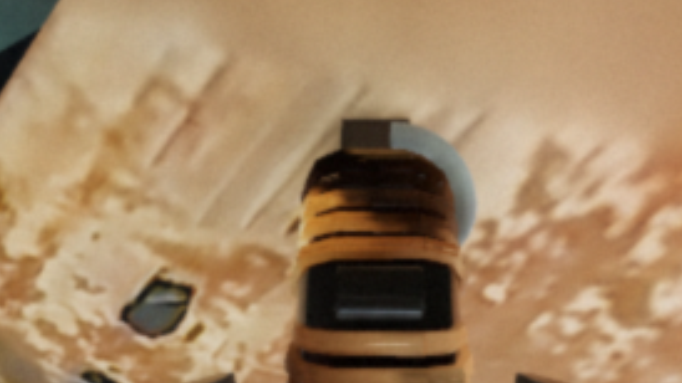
Prompt: ok so pixel (429, 381) and pixel (369, 167), which one is further away from the camera in this shot
Answer in JSON.
Response: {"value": "pixel (369, 167)"}

Prompt: What's the depth of pixel (603, 222) in this frame? In centimeters, please. No need to be exact. Answer in JSON.
Response: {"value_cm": 26}

Prompt: Which is further into the scene, pixel (673, 361) or pixel (207, 48)? Answer in JSON.
Response: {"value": "pixel (673, 361)"}

Prompt: Work out how far pixel (633, 222) is from the camera's viewpoint. In centimeters, please. No need to be exact. Answer in JSON.
Response: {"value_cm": 26}

Prompt: I'd like the distance from the camera to pixel (489, 237). In centimeters, please. No need to be exact. Answer in JSON.
Response: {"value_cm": 27}

Prompt: distance from pixel (673, 361) to pixel (207, 48)? In centimeters, please. No need to be exact. Answer in JSON.
Response: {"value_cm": 25}

